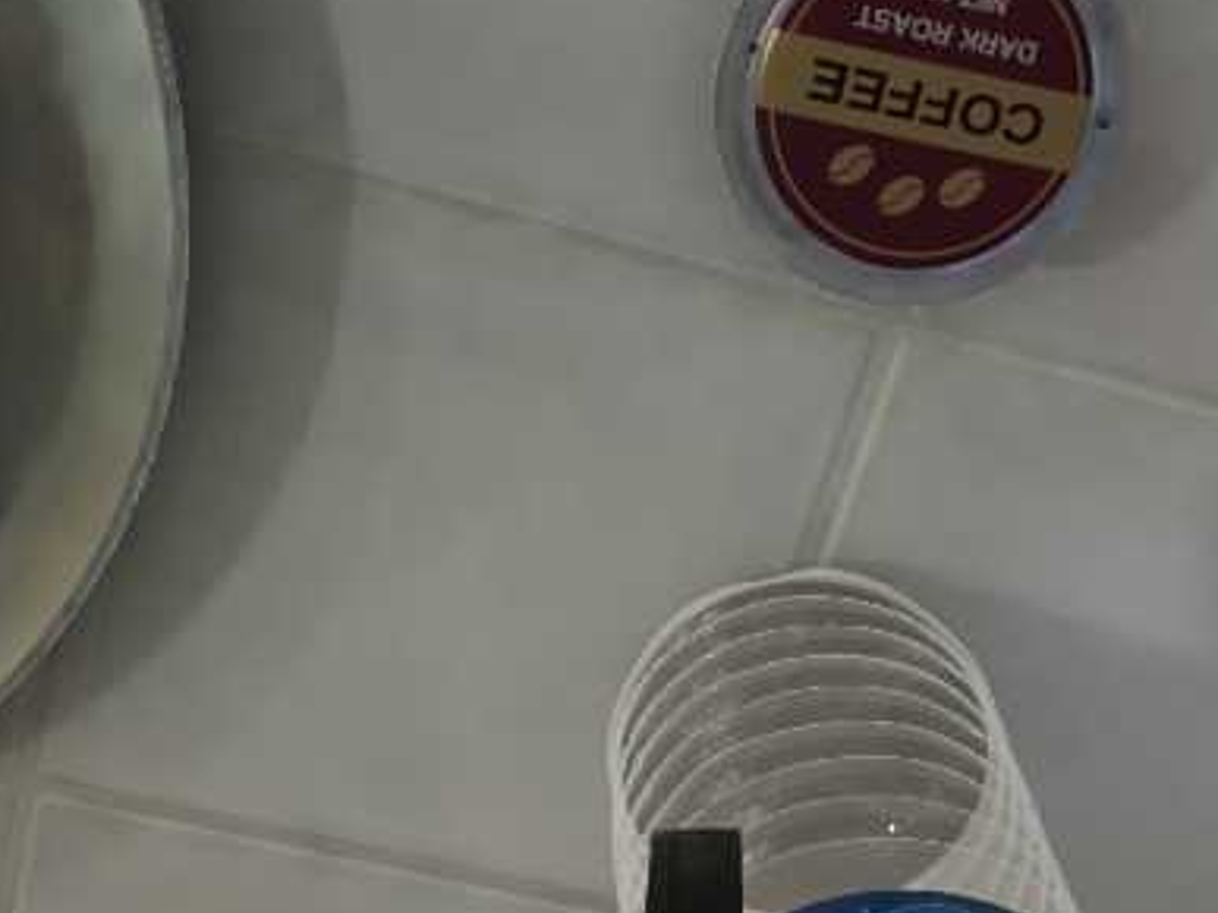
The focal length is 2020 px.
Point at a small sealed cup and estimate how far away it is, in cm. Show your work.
Location: (904, 77)
Opposite edges: (711, 91), (1132, 91)
Size in the image = 1132 - 711 = 421 px
Physical size ≈ 5.1 cm
Distance = focal length * physical size / size in the image = 2020 * 5.1 / 421 = 24.5 cm
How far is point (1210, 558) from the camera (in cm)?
32.3
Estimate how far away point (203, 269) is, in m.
0.29
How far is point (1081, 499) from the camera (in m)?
0.32
